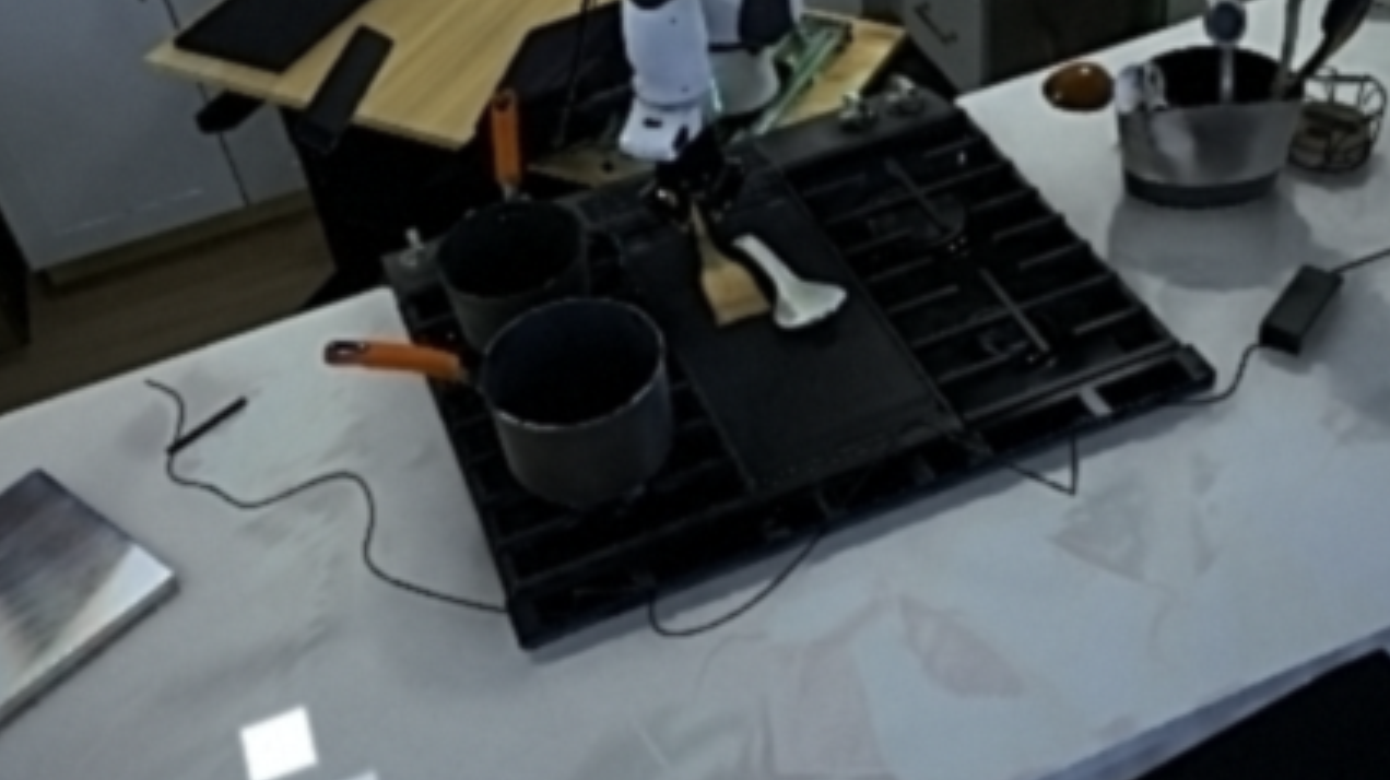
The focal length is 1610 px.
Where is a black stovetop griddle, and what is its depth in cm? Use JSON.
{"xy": [811, 398], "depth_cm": 172.0}
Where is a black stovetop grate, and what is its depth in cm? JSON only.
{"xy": [1034, 227], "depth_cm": 187.7}
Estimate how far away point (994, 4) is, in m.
3.17
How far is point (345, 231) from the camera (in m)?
3.14
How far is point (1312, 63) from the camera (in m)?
1.76
